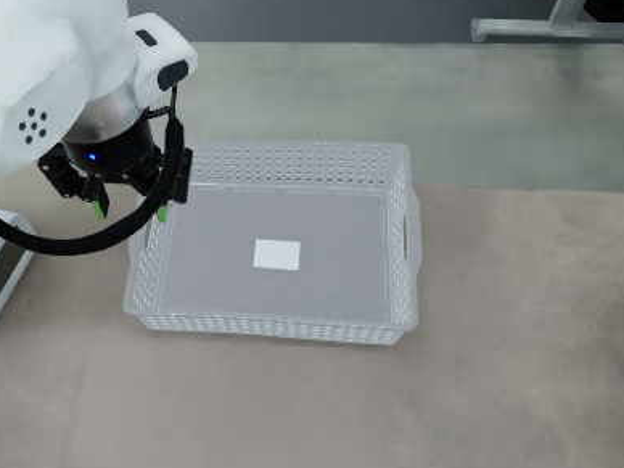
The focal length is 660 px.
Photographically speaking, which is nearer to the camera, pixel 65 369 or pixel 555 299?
pixel 65 369

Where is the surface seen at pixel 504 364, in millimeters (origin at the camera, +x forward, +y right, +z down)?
(701, 195, 133)

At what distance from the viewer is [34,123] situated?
382 millimetres

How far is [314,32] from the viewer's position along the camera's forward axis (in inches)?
84.89

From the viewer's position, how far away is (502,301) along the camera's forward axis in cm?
73.5

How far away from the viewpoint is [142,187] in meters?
0.598

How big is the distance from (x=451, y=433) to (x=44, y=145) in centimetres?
47.2

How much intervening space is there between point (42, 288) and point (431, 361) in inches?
16.98

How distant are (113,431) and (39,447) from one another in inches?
2.92

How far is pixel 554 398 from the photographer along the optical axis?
2.251ft

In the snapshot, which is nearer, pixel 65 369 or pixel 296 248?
pixel 65 369

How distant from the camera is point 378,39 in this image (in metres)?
2.148

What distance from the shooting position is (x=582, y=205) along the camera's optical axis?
79.9cm

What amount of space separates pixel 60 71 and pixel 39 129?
3.8 cm

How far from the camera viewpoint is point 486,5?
87.95 inches

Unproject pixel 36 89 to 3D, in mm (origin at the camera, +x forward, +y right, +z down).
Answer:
(369, -160, -84)
